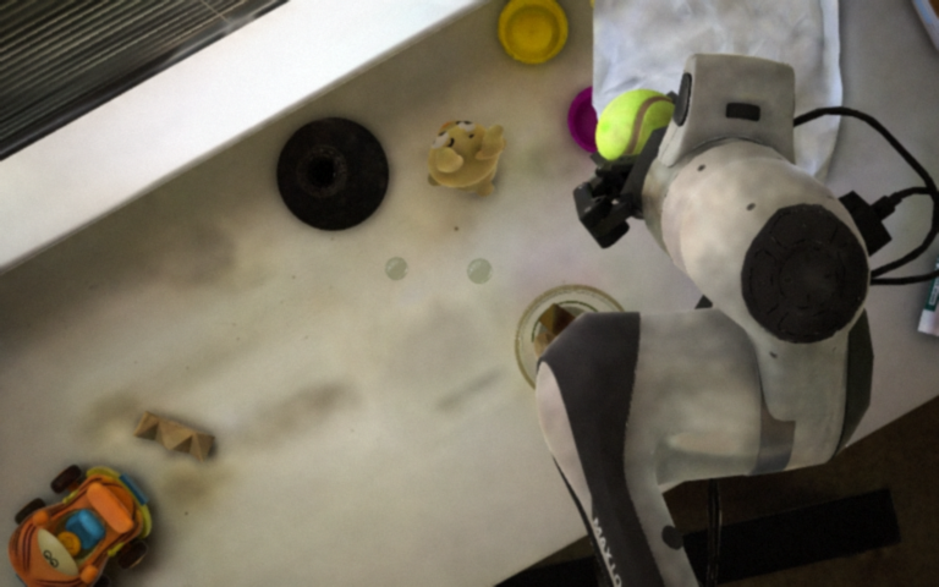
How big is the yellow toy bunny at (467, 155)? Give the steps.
Actual size ≈ 5.5 cm
Edge pixels: (431, 147), (497, 162)
Size in the image = √((497 - 431)² + (162 - 147)²) = 68 px
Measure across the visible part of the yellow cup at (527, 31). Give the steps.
Actual size ≈ 6.1 cm
Edge pixels: (497, 31), (567, 31)
Size in the image = 567 - 497 = 70 px
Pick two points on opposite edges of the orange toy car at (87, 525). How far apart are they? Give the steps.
Actual size ≈ 11.0 cm
Edge pixels: (18, 525), (151, 525)
Size in the image = 151 - 18 = 133 px
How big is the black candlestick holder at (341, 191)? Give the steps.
Actual size ≈ 9.7 cm
Edge pixels: (332, 117), (332, 231)
Size in the image = 231 - 117 = 114 px
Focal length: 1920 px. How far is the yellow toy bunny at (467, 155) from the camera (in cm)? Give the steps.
Distance = focal length · actual size / size in the image = 1920 · 5.5 / 68 = 155.3 cm
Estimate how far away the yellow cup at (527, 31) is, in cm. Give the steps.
Distance = focal length · actual size / size in the image = 1920 · 6.1 / 70 = 167.3 cm
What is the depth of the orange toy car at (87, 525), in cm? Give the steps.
Distance = focal length · actual size / size in the image = 1920 · 11.0 / 133 = 158.8 cm
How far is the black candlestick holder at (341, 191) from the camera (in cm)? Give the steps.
Distance = focal length · actual size / size in the image = 1920 · 9.7 / 114 = 163.4 cm
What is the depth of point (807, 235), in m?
0.99
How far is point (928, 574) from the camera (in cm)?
251.2
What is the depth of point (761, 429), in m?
1.05
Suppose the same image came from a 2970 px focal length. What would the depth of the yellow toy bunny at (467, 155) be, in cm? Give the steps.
Distance = focal length · actual size / size in the image = 2970 · 5.5 / 68 = 240.2 cm
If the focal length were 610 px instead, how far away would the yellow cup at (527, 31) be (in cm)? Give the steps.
Distance = focal length · actual size / size in the image = 610 · 6.1 / 70 = 53.2 cm
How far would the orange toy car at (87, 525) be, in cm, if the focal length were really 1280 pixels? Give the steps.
Distance = focal length · actual size / size in the image = 1280 · 11.0 / 133 = 105.9 cm
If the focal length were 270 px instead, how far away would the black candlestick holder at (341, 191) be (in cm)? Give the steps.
Distance = focal length · actual size / size in the image = 270 · 9.7 / 114 = 23.0 cm
